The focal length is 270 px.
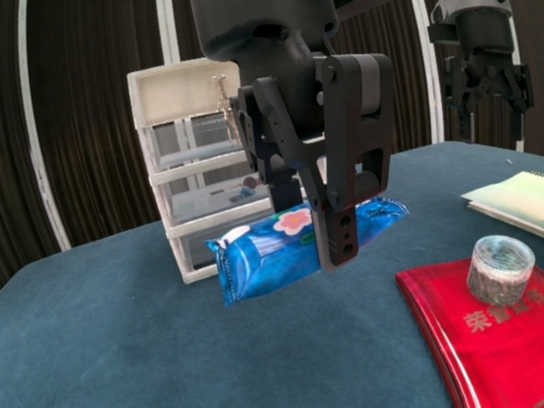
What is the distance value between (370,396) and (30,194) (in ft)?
2.969

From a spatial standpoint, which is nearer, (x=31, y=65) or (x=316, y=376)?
(x=316, y=376)

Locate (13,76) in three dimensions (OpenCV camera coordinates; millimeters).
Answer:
(-804, -397, 479)

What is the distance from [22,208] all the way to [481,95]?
0.978 metres

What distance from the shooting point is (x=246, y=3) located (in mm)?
88

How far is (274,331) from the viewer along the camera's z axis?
0.687 ft

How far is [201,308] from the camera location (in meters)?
0.251

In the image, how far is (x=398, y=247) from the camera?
0.954ft

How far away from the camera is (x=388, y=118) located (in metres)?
0.089

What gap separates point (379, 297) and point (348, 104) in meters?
0.200

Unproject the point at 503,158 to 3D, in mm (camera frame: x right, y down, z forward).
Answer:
(646, -127, 541)

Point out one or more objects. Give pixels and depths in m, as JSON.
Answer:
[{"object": "keys", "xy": [228, 117], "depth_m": 0.274}, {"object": "blue wet wipes pack", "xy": [260, 257], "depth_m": 0.132}]

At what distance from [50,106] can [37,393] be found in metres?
0.830

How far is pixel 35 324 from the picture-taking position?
225mm

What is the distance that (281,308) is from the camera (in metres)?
0.236

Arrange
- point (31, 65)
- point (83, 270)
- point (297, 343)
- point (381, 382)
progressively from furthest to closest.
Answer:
point (31, 65) → point (83, 270) → point (297, 343) → point (381, 382)

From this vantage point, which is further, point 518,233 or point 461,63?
point 518,233

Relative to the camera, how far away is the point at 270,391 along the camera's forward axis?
153 millimetres
